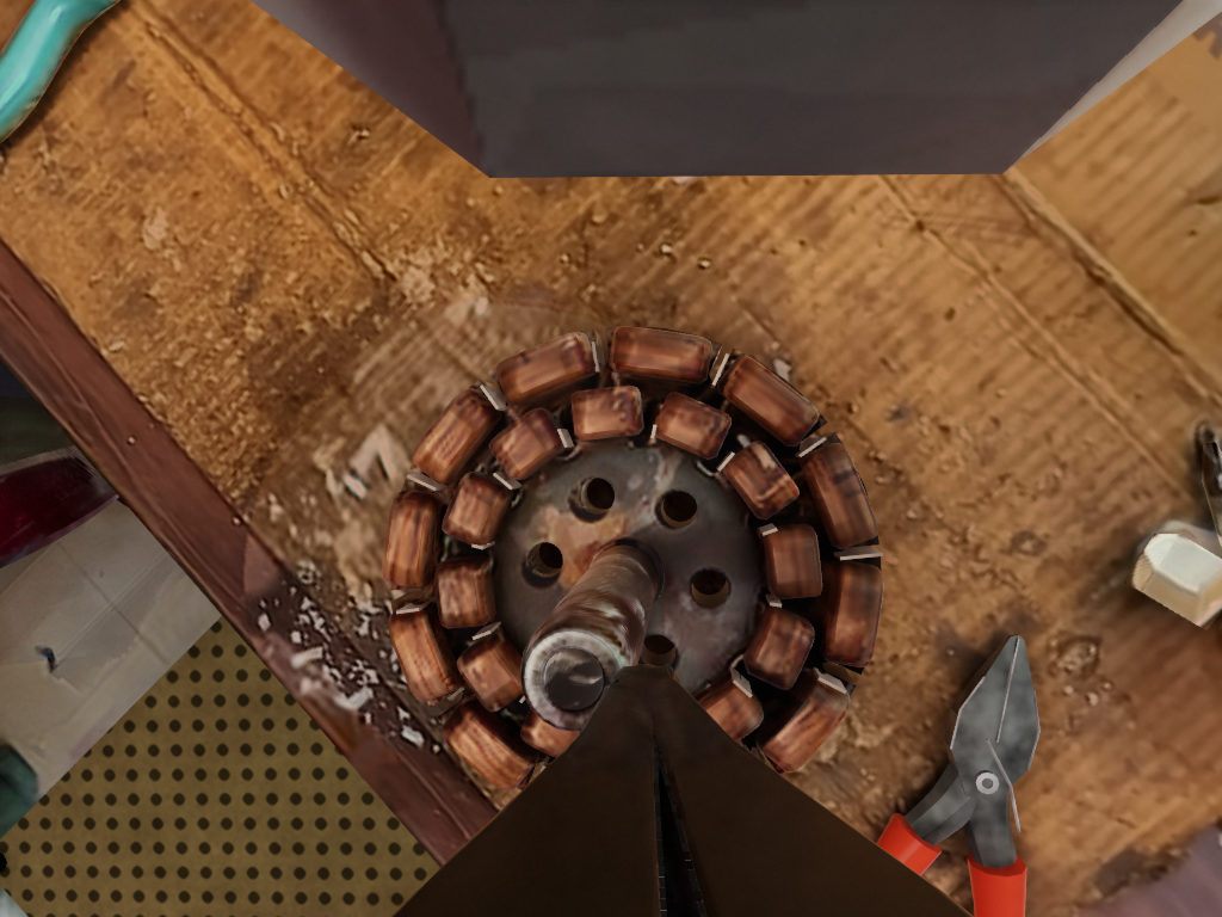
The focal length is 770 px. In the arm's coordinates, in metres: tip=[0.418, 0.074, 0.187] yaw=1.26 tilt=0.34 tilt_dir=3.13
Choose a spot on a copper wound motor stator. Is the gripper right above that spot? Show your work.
Copper wound motor stator: pixel (769, 642)
Going straight down, the gripper lands at: (665, 587)
Error right in the image ≈ 0.026 m
Error up in the image ≈ -0.012 m
Image right, in the arm's axes = (cos(yaw), sin(yaw)) = (cos(1.26), sin(1.26)) = (0.306, 0.952)
Image up, in the arm's axes = (-sin(yaw), cos(yaw)) = (-0.952, 0.306)
Move = error right × image right + error up × image up = 0.026 × (0.306, 0.952) + (-0.012) × (-0.952, 0.306) = (0.019, 0.021) m
New position = tip + move = (0.418, 0.074) + (0.019, 0.021) = (0.437, 0.095) m
Distance to move = √(0.019² + 0.021²) = 0.028 m
Lined up (within 0.02 m)? 0.028 ≥ 0.02, so no
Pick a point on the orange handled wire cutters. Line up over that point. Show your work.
Orange handled wire cutters: pixel (983, 731)
Going straight down, the gripper lands at: (665, 587)
Error right in the image ≈ 0.092 m
Error up in the image ≈ -0.046 m
Image right, in the arm's axes = (cos(yaw), sin(yaw)) = (cos(1.26), sin(1.26)) = (0.306, 0.952)
Image up, in the arm's axes = (-sin(yaw), cos(yaw)) = (-0.952, 0.306)
Move = error right × image right + error up × image up = 0.092 × (0.306, 0.952) + (-0.046) × (-0.952, 0.306) = (0.072, 0.074) m
New position = tip + move = (0.418, 0.074) + (0.072, 0.074) = (0.490, 0.148) m
Distance to move = √(0.072² + 0.074²) = 0.103 m
Already lined up (within 0.02 m)? 0.103 ≥ 0.02, so no
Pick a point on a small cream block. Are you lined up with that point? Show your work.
Small cream block: pixel (1178, 572)
Going straight down, the gripper lands at: (665, 587)
Error right in the image ≈ 0.143 m
Error up in the image ≈ 0.001 m
Image right, in the arm's axes = (cos(yaw), sin(yaw)) = (cos(1.26), sin(1.26)) = (0.306, 0.952)
Image up, in the arm's axes = (-sin(yaw), cos(yaw)) = (-0.952, 0.306)
Move = error right × image right + error up × image up = 0.143 × (0.306, 0.952) + 0.001 × (-0.952, 0.306) = (0.043, 0.136) m
New position = tip + move = (0.418, 0.074) + (0.043, 0.136) = (0.461, 0.210) m
Distance to move = √(0.043² + 0.136²) = 0.143 m
Lined up (within 0.02 m)? 0.143 ≥ 0.02, so no
